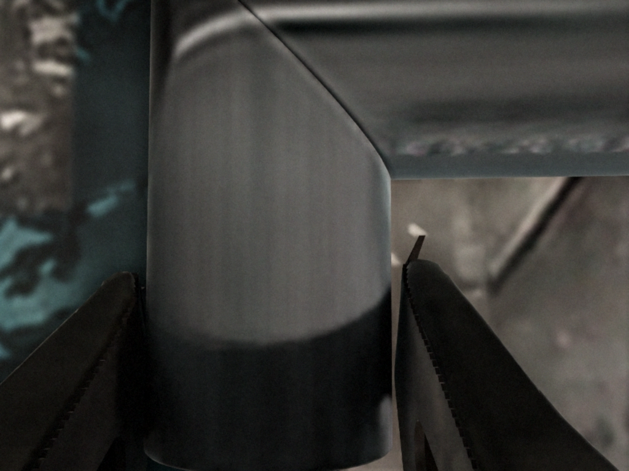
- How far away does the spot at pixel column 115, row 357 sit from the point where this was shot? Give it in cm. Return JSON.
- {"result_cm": 7.5}
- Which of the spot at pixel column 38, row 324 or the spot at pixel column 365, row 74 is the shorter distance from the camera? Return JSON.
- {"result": "spot at pixel column 365, row 74"}
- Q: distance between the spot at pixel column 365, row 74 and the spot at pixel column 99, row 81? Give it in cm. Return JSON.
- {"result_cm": 5.5}
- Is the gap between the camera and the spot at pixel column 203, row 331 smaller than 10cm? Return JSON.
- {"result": true}
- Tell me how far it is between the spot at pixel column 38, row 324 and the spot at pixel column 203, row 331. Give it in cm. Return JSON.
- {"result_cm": 5.0}
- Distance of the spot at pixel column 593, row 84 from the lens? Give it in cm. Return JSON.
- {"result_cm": 7.6}
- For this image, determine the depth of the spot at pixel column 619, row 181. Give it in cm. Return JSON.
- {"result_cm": 11.4}
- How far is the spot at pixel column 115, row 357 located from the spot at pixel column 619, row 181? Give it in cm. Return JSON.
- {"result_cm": 7.9}
